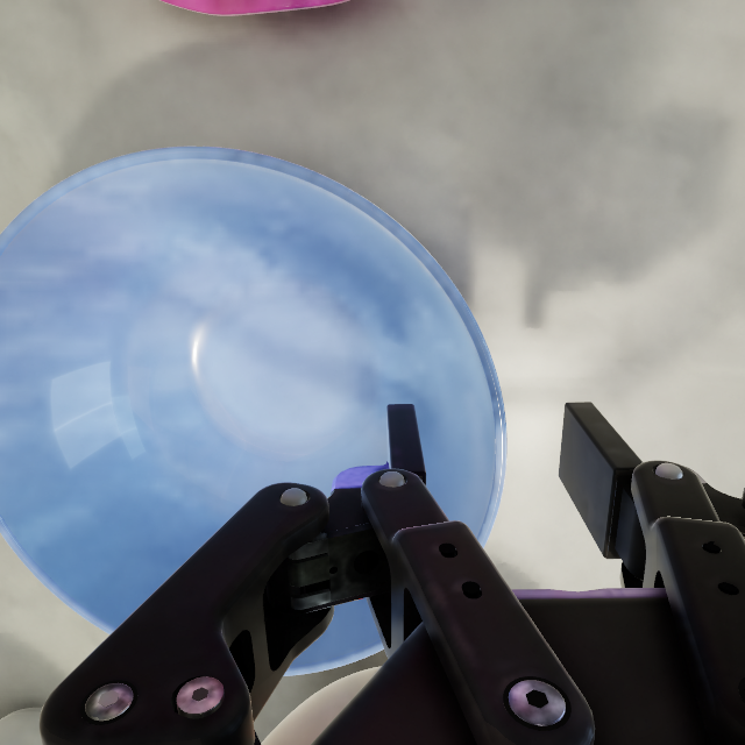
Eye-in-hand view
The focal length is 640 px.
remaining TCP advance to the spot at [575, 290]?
6.0 cm
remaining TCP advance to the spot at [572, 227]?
6.1 cm
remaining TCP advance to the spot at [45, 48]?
8.4 cm
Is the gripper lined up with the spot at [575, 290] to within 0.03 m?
no
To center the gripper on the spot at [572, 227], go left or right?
right
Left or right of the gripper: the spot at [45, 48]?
left
